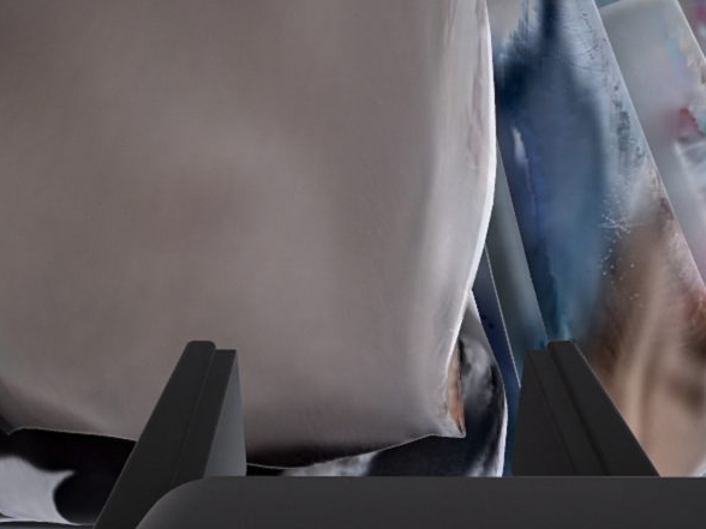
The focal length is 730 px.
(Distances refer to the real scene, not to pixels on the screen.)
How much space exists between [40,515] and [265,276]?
0.387ft

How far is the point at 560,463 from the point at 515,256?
7.78 inches

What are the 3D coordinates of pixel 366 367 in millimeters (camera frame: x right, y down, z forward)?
(3, 25, 176)

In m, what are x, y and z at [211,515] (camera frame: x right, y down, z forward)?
(-0.004, 0.008, 0.022)

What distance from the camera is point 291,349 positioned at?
184mm

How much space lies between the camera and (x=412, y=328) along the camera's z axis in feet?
0.571

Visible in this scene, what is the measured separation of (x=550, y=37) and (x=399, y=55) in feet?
0.544

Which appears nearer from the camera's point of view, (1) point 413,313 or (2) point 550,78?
(1) point 413,313

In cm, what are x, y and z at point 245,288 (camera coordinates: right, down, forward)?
(-2.8, 0.6, 19.1)

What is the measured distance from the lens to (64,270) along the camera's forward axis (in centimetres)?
21.2

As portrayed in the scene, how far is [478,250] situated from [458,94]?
0.042 meters

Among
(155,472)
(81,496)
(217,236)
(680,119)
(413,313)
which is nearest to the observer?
(155,472)

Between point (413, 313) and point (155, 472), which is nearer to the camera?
point (155, 472)

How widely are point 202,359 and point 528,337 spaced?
0.183m

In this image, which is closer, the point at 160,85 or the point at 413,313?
the point at 413,313

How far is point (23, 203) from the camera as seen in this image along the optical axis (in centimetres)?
23.1

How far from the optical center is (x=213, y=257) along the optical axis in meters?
0.196

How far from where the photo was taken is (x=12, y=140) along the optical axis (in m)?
0.246

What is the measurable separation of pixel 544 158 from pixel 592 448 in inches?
9.25

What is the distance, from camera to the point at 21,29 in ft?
0.871

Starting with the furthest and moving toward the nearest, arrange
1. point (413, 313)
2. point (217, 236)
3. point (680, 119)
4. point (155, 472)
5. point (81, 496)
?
1. point (680, 119)
2. point (81, 496)
3. point (217, 236)
4. point (413, 313)
5. point (155, 472)

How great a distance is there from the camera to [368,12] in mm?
204

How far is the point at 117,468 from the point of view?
21.2cm
